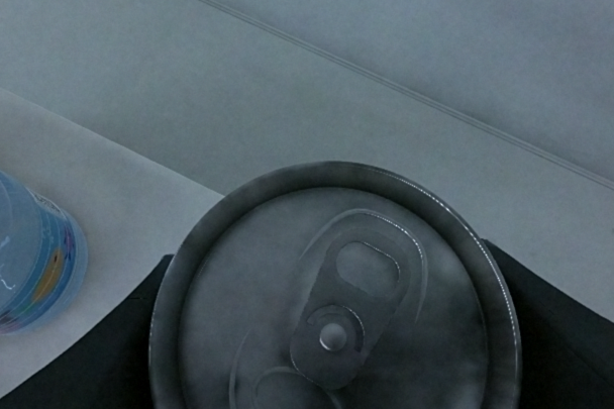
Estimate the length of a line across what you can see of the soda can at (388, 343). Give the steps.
Physical span ≈ 5.5 cm
Opposite edges: (148, 343), (521, 343)
Apparent span = 521 - 148 = 373 px
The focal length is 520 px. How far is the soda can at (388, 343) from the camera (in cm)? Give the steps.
Depth = focal length * physical span / apparent span = 520 * 5.5 / 373 = 7.7 cm
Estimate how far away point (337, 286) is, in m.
0.081
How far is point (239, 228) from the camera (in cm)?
8.6
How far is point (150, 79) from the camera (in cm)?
46.7
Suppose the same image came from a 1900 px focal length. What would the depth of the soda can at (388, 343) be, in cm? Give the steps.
Depth = focal length * physical span / apparent span = 1900 * 5.5 / 373 = 28.0 cm
